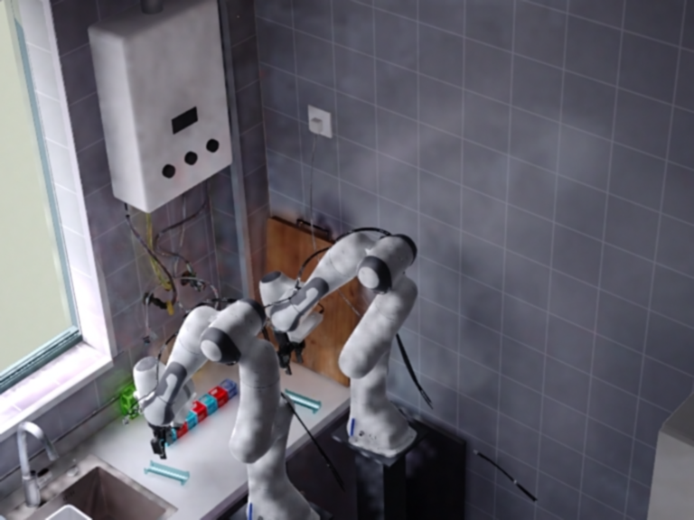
(1) Taking depth into account, what's the distance between the translucent teal holder @ (174, 471) and the chrome tap @ (32, 493), in feet? Just the number.
Solution: 1.4
(2) What's the distance from my viewpoint to the translucent teal holder @ (174, 471), in feet? Just the number.
Solution: 13.8
(3) Depth to the chrome tap @ (32, 493), please. Measure in feet. Just the number.
Solution: 13.5
